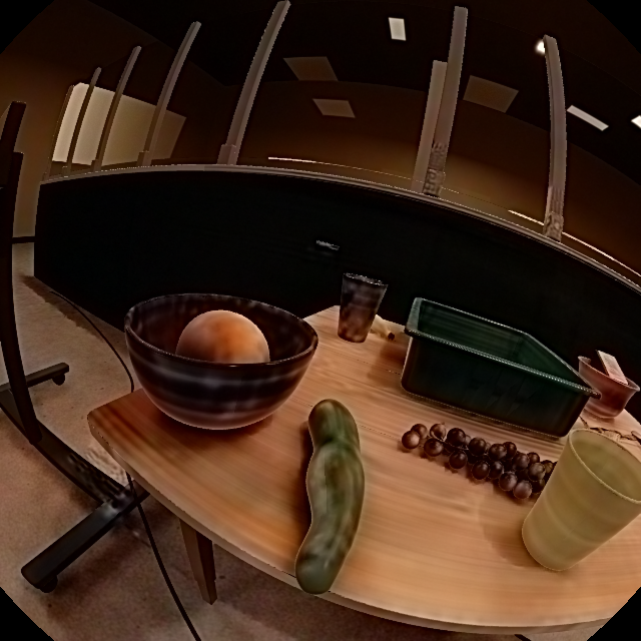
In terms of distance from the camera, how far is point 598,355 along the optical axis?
1.233 feet

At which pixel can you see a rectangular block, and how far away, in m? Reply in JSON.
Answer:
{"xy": [601, 364], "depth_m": 0.347}

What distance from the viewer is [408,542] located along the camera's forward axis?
0.420ft

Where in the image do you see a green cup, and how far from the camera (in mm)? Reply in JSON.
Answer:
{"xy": [603, 477], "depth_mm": 115}

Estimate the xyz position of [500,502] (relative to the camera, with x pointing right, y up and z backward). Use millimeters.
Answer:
(140, -141, -161)

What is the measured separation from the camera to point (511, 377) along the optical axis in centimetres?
26.1

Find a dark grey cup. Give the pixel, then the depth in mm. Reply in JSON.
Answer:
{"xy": [360, 298], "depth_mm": 425}

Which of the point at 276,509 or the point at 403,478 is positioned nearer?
the point at 276,509

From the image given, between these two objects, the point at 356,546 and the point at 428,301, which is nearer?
the point at 356,546

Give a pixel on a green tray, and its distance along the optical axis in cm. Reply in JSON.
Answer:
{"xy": [517, 368], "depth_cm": 24.8}

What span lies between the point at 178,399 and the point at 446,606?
187 millimetres

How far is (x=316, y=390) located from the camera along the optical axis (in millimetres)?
288

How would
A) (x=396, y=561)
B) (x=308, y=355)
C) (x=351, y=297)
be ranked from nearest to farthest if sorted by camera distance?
(x=396, y=561)
(x=308, y=355)
(x=351, y=297)

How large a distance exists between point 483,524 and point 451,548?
3.8cm

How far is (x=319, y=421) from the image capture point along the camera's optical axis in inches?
7.63

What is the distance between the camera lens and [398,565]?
0.11 meters

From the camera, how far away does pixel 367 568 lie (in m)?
0.11

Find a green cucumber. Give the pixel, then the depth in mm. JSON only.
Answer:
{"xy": [338, 455], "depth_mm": 152}

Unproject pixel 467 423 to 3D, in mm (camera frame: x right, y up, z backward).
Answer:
(162, -113, -275)

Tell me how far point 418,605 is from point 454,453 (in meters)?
0.13

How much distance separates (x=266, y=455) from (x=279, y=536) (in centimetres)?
6.6

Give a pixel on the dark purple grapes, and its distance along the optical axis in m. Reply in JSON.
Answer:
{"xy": [537, 474], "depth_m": 0.160}

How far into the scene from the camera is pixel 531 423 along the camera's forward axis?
26.0cm
